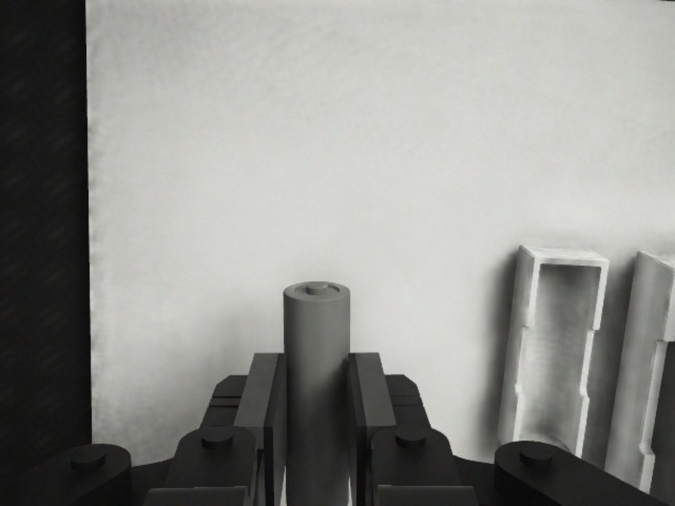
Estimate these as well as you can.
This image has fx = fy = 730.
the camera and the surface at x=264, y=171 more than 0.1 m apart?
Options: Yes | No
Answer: Yes
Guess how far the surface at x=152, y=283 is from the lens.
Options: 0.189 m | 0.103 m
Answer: 0.189 m
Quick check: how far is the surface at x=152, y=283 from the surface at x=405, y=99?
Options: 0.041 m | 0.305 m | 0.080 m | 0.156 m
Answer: 0.080 m
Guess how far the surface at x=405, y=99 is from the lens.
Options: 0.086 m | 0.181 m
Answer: 0.181 m
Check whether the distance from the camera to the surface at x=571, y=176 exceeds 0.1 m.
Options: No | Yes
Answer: Yes
